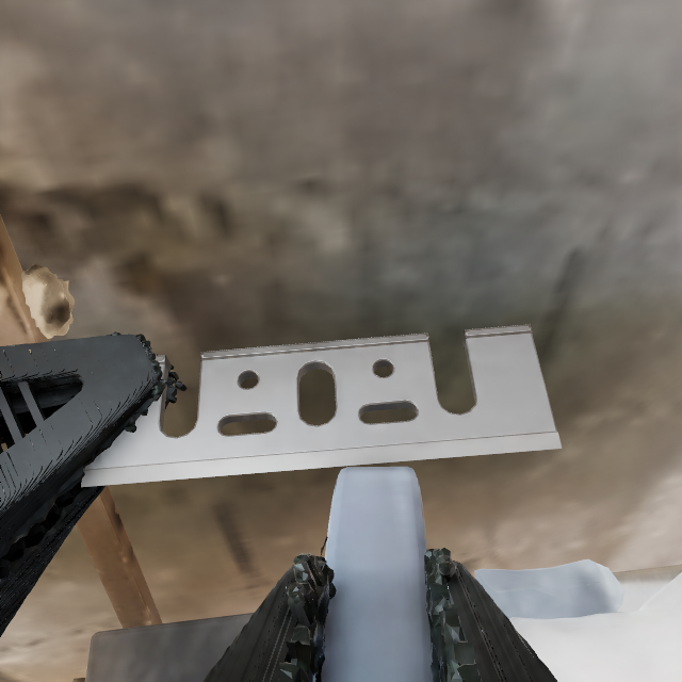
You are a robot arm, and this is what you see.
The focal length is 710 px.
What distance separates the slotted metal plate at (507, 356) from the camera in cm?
Approximately 14.8 cm.
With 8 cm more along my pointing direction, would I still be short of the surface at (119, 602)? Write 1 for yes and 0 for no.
1
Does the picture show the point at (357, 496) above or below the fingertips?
The point at (357, 496) appears above the fingertips in the picture.
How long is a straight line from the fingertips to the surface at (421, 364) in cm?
Close to 6.2 cm.
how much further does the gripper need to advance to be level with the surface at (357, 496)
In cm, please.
2.3 cm more.
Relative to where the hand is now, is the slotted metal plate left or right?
Right, as far as I can tell.
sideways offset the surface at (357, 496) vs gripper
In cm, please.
About 0.3 cm left.
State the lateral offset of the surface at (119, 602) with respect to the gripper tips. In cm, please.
Looks like 12.2 cm left.
